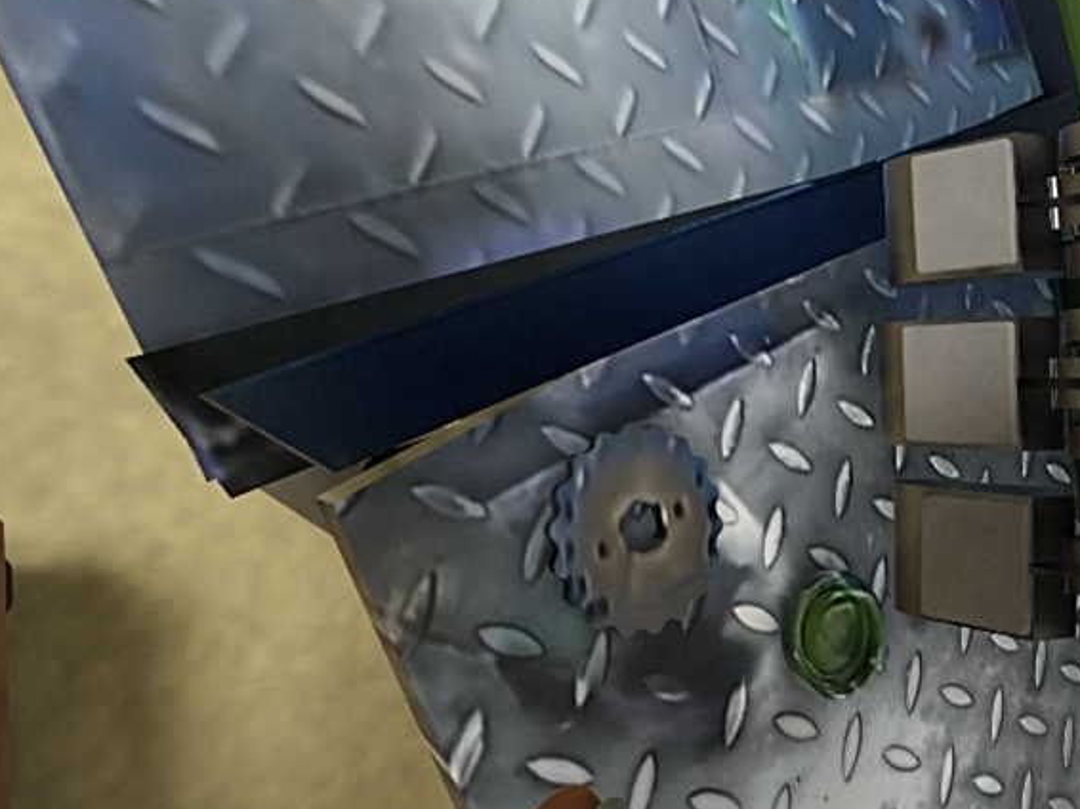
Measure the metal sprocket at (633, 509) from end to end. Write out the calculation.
Actual size: about 7.4 cm
Edges: (633, 423), (633, 635)
Size in pixels = 635 - 423 = 212 px
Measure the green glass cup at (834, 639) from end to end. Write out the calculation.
Actual size: about 5.0 cm
Edges: (834, 570), (834, 700)
Size in pixels = 700 - 570 = 130 px
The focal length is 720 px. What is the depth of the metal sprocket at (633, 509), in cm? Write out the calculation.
Distance = focal length * actual size / size in pixels = 720 * 7.4 / 212 = 25.1 cm
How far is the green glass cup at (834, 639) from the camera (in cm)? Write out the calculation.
Distance = focal length * actual size / size in pixels = 720 * 5.0 / 130 = 27.7 cm
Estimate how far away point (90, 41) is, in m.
0.195
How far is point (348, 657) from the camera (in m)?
0.883
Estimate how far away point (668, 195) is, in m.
0.291
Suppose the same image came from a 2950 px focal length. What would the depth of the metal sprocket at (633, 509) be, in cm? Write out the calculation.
Distance = focal length * actual size / size in pixels = 2950 * 7.4 / 212 = 103.0 cm
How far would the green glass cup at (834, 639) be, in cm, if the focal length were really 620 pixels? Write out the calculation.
Distance = focal length * actual size / size in pixels = 620 * 5.0 / 130 = 23.8 cm
